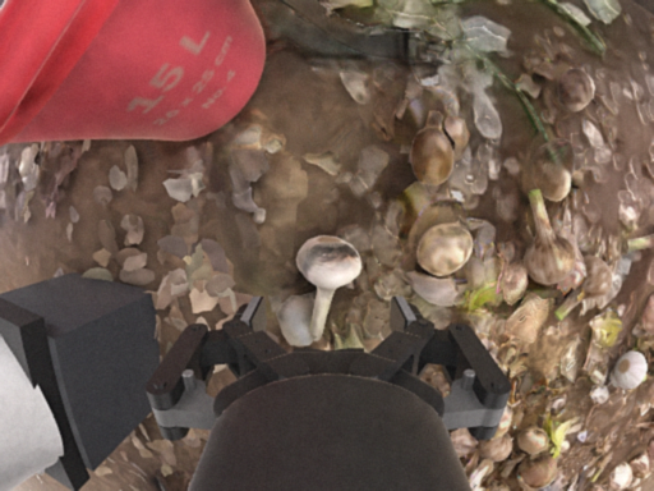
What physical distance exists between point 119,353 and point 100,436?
85mm

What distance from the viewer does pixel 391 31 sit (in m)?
0.260

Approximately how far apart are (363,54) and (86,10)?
0.249m

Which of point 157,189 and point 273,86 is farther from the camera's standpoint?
point 157,189

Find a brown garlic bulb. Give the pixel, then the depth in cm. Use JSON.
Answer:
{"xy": [427, 166], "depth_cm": 23.6}

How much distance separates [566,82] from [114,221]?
0.492m

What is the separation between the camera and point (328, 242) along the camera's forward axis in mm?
267

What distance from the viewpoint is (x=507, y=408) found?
0.271 meters

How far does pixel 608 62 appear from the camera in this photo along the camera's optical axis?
239mm

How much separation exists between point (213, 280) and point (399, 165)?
207 mm

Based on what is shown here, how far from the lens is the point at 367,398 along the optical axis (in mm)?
69

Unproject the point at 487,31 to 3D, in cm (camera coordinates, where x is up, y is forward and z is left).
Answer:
(21.5, 25.3, -16.1)

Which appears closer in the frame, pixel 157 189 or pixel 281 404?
pixel 281 404

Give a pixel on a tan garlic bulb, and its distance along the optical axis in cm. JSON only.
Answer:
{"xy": [547, 248], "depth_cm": 24.2}

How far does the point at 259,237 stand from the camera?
297 millimetres

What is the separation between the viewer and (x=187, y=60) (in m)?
0.161

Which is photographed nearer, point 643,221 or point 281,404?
point 281,404

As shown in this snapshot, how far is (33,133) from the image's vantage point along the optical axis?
4.64 inches

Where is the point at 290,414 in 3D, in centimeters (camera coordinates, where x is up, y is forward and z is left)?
(-3.6, 6.3, 0.8)
